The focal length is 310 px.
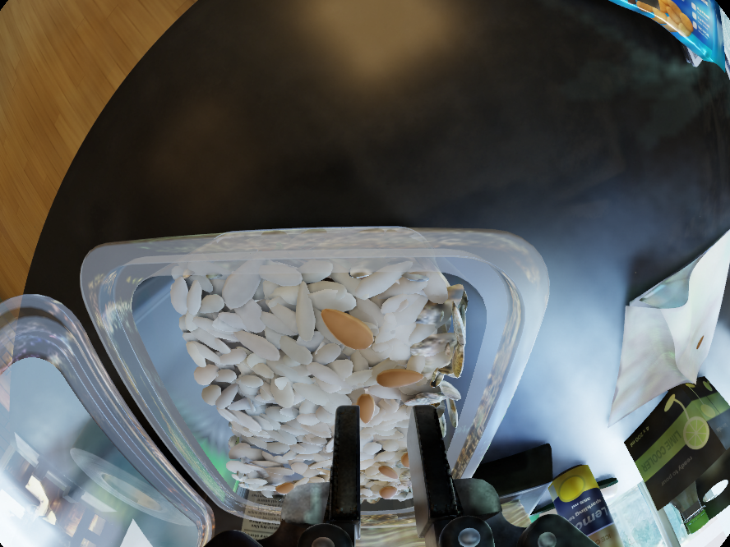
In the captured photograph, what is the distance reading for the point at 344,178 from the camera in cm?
11.9

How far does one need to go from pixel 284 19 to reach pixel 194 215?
0.304ft

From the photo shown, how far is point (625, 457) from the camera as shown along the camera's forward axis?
27.8 cm

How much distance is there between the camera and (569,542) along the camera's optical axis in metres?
0.04

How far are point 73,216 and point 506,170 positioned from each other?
0.743 feet

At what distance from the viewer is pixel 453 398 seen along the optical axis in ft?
0.32

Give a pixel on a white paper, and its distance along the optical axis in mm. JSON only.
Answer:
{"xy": [675, 321], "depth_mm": 129}

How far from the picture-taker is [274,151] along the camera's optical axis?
0.372ft

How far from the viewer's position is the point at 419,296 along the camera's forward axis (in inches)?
3.45

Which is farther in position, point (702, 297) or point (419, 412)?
point (702, 297)

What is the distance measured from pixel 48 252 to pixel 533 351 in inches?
12.51

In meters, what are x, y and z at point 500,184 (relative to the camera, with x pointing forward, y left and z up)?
(0.121, -0.058, 0.038)

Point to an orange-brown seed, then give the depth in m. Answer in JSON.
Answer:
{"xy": [348, 333], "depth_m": 0.087}

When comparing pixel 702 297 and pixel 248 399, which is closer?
pixel 248 399

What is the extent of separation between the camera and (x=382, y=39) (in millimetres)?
94

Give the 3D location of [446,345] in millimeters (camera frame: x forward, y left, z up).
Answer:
(94, -26, -23)

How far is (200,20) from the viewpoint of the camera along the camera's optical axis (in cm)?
8.5

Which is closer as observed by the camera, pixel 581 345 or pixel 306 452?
pixel 306 452

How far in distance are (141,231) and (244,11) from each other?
0.369 feet
